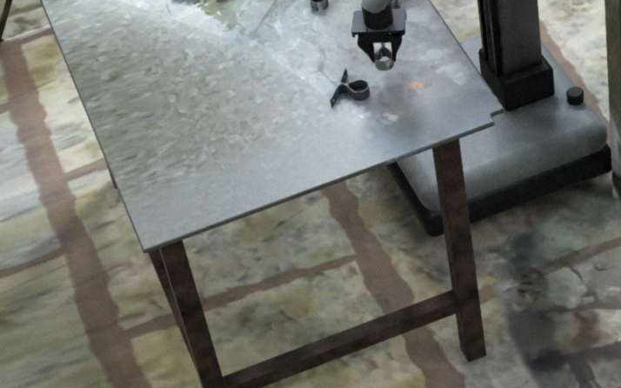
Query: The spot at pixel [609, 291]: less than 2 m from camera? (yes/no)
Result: no
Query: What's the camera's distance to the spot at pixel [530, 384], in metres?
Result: roughly 3.92 m
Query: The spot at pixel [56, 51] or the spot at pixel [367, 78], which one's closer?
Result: the spot at pixel [367, 78]
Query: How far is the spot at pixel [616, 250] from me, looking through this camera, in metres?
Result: roughly 4.15 m
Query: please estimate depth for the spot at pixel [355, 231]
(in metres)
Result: roughly 4.32 m
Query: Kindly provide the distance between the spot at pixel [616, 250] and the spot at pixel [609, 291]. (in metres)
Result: roughly 0.13 m
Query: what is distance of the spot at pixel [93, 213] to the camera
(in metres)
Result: roughly 4.49 m
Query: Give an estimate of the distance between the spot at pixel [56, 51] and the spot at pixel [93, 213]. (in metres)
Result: roughly 0.67 m
